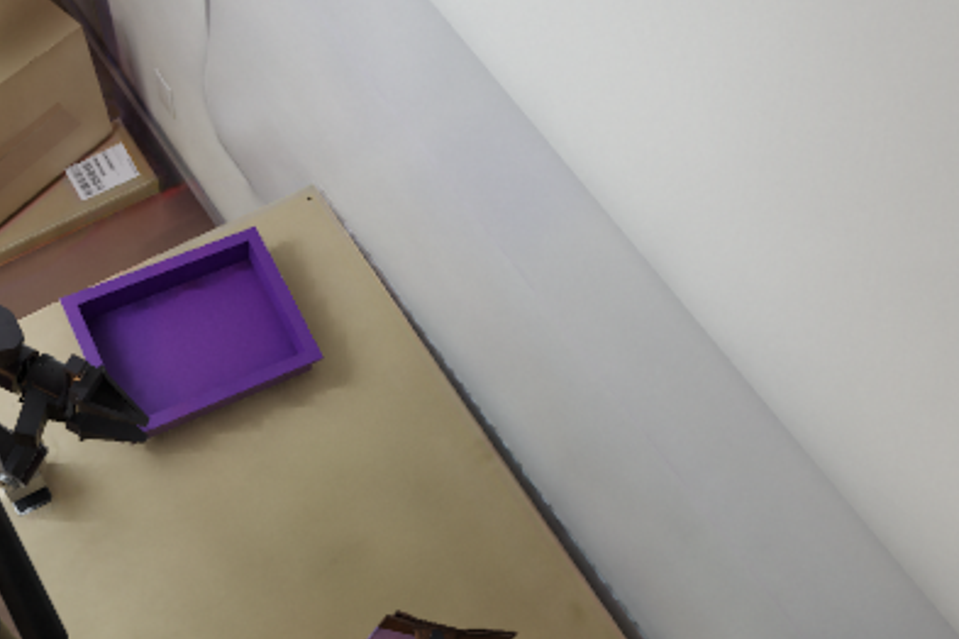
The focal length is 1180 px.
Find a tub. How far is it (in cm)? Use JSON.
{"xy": [152, 340], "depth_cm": 198.1}
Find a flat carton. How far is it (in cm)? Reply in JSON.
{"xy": [74, 193], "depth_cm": 290.6}
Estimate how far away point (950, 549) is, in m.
1.126
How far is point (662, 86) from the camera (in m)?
1.156
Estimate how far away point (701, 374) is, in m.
1.350
